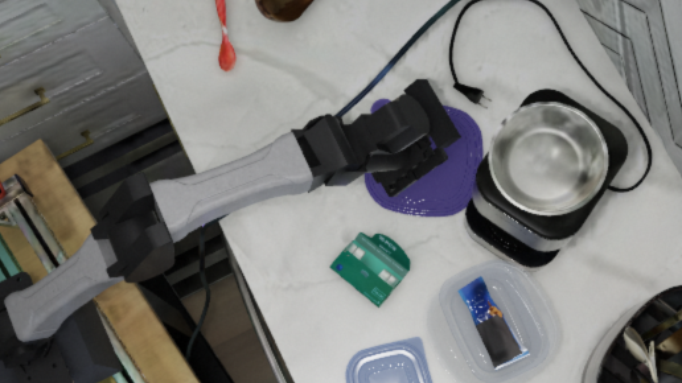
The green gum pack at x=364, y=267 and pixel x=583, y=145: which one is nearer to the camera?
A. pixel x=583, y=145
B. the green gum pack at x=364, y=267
A
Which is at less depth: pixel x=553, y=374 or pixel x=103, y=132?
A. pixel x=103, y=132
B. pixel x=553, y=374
B
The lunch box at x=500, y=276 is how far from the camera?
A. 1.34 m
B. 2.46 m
A
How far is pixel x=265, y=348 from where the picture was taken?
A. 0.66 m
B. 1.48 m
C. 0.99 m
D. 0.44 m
B
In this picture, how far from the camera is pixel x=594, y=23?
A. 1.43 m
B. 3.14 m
A
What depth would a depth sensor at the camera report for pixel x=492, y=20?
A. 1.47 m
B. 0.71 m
A
